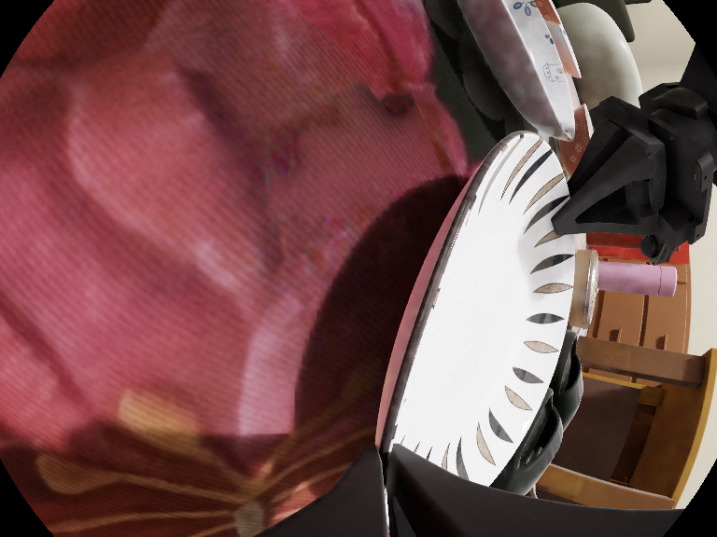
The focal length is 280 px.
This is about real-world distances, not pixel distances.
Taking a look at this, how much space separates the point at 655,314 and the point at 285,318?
1.133 meters

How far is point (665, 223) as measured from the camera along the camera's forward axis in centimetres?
9.4

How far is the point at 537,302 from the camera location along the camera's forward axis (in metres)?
0.168

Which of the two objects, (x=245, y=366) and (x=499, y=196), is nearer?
(x=245, y=366)

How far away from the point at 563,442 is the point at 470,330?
2.336 feet

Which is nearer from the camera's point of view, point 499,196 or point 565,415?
point 499,196

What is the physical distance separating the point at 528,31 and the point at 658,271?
0.507 metres

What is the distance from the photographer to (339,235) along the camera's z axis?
0.081m

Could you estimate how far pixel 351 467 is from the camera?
0.040 m

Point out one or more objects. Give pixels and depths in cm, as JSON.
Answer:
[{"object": "pink drinking flask", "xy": [608, 274], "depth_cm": 40.9}, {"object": "white cottage plate", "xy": [505, 31], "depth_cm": 8.9}]

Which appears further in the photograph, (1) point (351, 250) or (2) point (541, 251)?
(2) point (541, 251)

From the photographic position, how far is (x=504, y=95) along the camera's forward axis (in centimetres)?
15.5

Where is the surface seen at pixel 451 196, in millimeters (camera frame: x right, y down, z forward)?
(40, -32, 115)

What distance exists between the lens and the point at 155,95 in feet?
0.147

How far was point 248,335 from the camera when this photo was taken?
6.6cm

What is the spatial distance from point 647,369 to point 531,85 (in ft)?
1.916

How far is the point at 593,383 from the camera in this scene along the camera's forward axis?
0.489 m

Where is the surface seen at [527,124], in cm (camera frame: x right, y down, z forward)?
(14.2, -12.1, 18.4)
